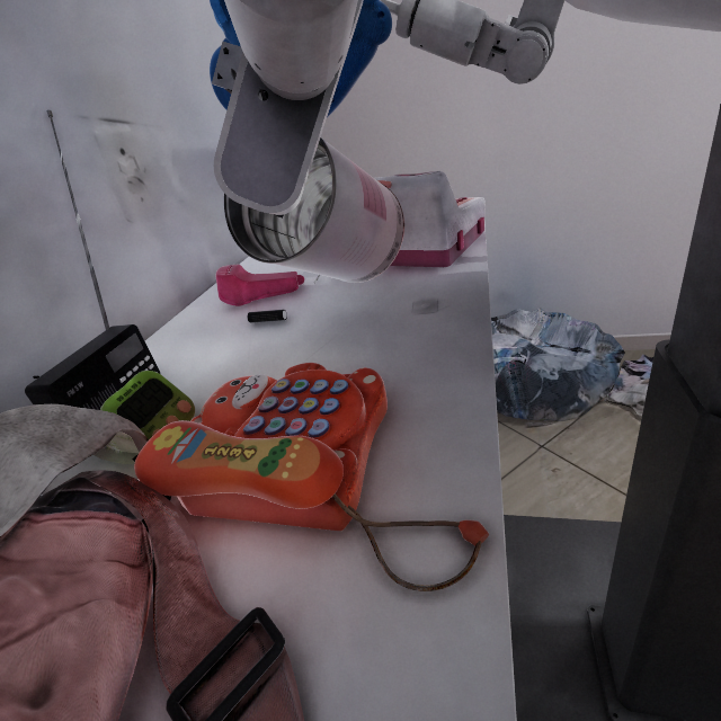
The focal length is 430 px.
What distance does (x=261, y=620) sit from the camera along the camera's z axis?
200 mm

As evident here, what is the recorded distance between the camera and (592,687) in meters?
0.696

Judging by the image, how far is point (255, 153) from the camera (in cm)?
23.3

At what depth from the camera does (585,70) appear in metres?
1.429

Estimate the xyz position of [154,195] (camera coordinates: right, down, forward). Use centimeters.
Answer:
(-29.1, -23.4, 60.9)

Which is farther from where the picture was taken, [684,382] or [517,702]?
[517,702]

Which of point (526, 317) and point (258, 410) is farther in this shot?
point (526, 317)

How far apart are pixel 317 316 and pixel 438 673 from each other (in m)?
0.408

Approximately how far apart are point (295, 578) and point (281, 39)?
0.823ft

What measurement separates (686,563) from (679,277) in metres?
1.649

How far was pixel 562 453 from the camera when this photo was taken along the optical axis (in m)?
1.486

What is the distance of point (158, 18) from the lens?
2.063 ft

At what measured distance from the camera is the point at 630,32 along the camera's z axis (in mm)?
1354

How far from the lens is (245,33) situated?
160 mm

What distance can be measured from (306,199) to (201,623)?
45.8cm

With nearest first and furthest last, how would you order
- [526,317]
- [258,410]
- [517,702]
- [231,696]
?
1. [231,696]
2. [258,410]
3. [517,702]
4. [526,317]

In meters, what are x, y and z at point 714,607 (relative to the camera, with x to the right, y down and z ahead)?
(0.400, 0.279, 0.486)
